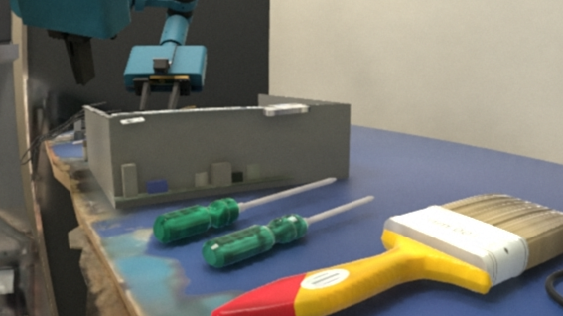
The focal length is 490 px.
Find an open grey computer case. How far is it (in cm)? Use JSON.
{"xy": [248, 151], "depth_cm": 54.2}
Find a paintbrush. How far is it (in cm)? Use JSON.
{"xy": [470, 231], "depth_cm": 33.2}
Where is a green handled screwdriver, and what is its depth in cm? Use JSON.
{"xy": [183, 222], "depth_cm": 38.4}
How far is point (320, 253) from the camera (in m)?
0.373
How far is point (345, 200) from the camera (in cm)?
52.4
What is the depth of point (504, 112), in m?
0.876
